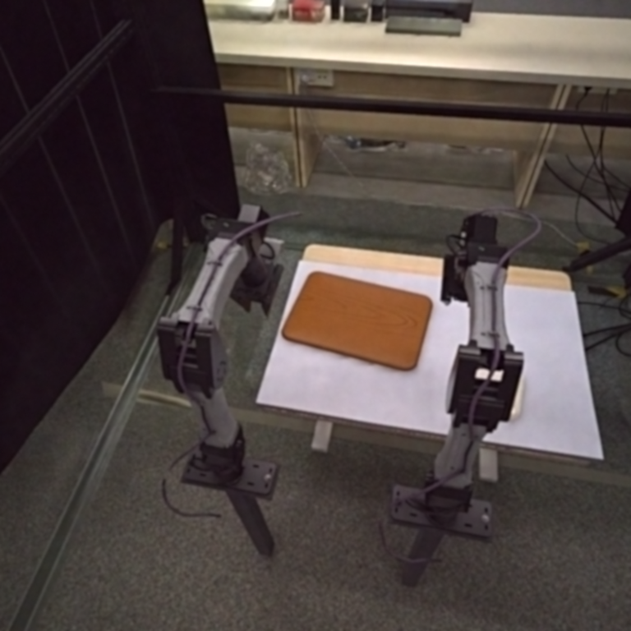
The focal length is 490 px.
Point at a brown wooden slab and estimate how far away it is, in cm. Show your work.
Position in the image: (390, 324)
Endpoints: (295, 301), (425, 336)
Span in the image = √((425 − 295)² + (336 − 301)²) = 135 px
Real span ≈ 37.3 cm
Distance = focal length × real span ÷ span in the image = 490 × 37.3 ÷ 135 = 135.4 cm
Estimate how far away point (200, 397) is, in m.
0.847
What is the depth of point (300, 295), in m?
1.419
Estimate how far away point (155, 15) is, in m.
1.813
